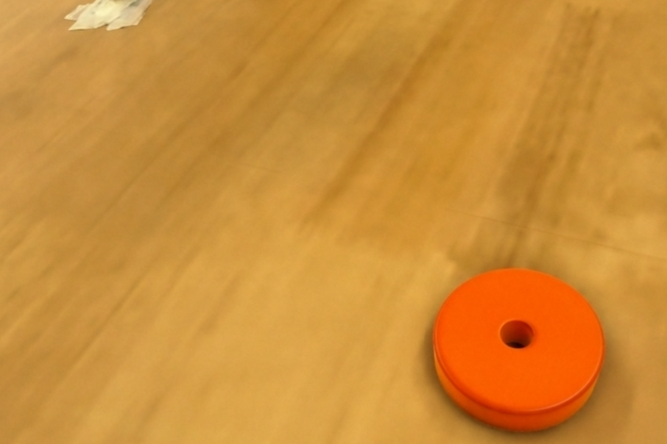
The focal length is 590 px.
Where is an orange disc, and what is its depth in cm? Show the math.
Position in the image: (560, 389)
Edges: (435, 322), (597, 376)
Span in the image = √((597 − 435)² + (376 − 322)²) = 171 px
Real span ≈ 3.6 cm
Depth = focal length × real span / span in the image = 590 × 3.6 / 171 = 12.4 cm
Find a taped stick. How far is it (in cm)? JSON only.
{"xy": [124, 1], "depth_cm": 27.4}
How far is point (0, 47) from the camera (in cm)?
27.2
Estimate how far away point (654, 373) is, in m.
0.130
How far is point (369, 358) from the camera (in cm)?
14.3
